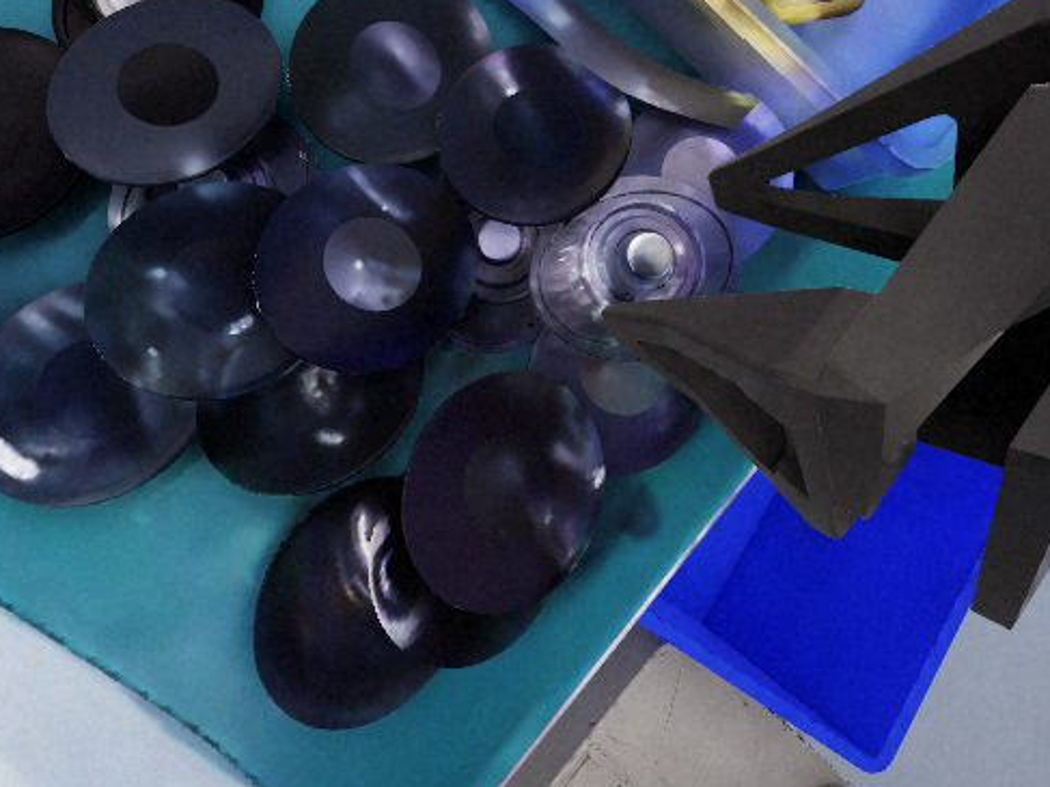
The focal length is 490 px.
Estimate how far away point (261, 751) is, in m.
0.172
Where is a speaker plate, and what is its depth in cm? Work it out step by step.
Pixel: (628, 408)
Edge pixels: (530, 347), (670, 454)
Size in pixels = √((670 − 530)² + (454 − 347)²) = 176 px
True size ≈ 6.4 cm
Distance from the camera = focal length × true size / size in pixels = 490 × 6.4 / 176 = 17.8 cm
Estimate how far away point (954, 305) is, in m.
0.072
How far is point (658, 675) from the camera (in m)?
0.618
